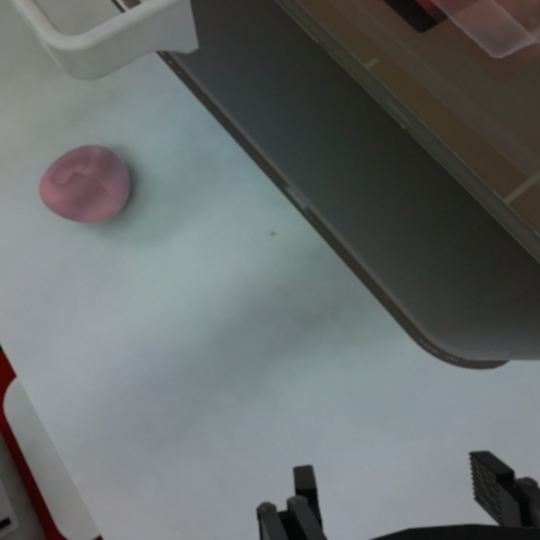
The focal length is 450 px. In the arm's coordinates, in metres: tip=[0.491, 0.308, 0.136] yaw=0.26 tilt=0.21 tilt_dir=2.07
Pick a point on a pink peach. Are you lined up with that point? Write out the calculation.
Pink peach: pixel (86, 170)
Where the gripper would land: (349, 432)
Error right in the picture: about -0.172 m
Error up in the picture: about 0.196 m
Picture right, in the arm's axes = (cos(yaw), sin(yaw)) = (cos(0.26), sin(0.26)) = (0.966, 0.257)
Picture up, in the arm's axes = (-sin(yaw), cos(yaw)) = (-0.257, 0.966)
Move = error right * picture right + error up * picture up = -0.172 * (0.966, 0.257) + 0.196 * (-0.257, 0.966) = (-0.217, 0.145) m
Goal = tip + move = (0.491, 0.308) + (-0.217, 0.145) = (0.274, 0.453) m
Distance to move = sqrt((-0.217)^2 + 0.145^2) = 0.261 m
Lined up (within 0.02 m)? 0.261 >= 0.02, so no
